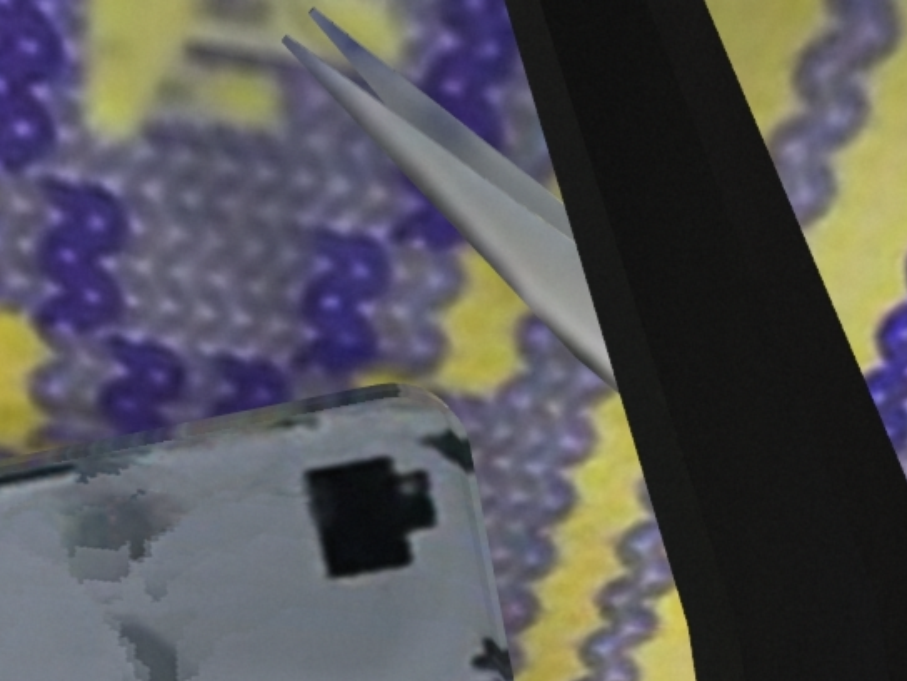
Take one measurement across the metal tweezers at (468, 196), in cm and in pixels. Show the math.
Physical size ≈ 1.0 cm
Endpoints: (445, 218), (508, 159)
Size in pixels = sqrt((508 - 445)^2 + (218 - 159)^2) = 86 px
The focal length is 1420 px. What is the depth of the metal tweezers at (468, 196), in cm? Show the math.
Depth = focal length * physical size / size in pixels = 1420 * 1.0 / 86 = 16.5 cm
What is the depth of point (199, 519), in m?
0.190
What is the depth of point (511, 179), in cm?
16.4
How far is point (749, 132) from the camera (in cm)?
2.1
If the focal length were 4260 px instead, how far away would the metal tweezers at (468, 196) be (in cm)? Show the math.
Depth = focal length * physical size / size in pixels = 4260 * 1.0 / 86 = 49.5 cm
